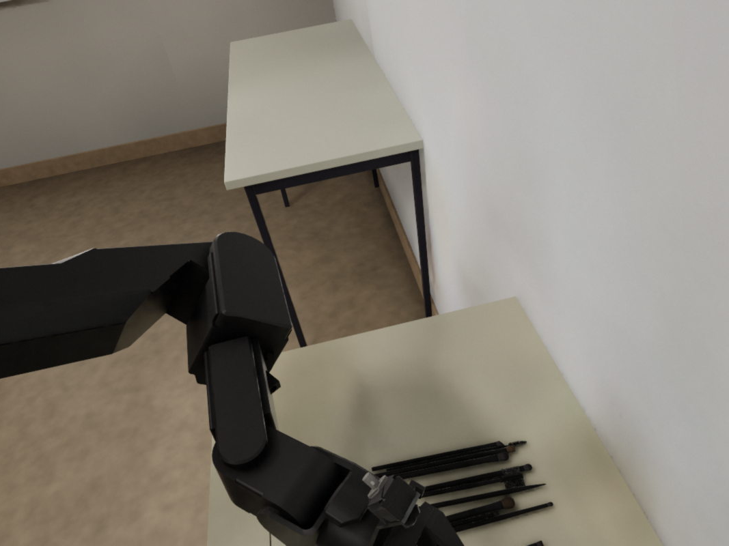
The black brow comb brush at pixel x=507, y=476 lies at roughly 69.8 cm from the camera.
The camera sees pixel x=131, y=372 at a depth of 202.0 cm.
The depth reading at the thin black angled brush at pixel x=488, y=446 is 73.5 cm.
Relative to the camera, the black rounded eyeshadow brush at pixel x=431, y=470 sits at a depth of 71.9 cm.
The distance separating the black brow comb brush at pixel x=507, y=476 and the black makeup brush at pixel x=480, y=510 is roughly 5.9 cm.
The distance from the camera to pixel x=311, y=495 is 47.9 cm.
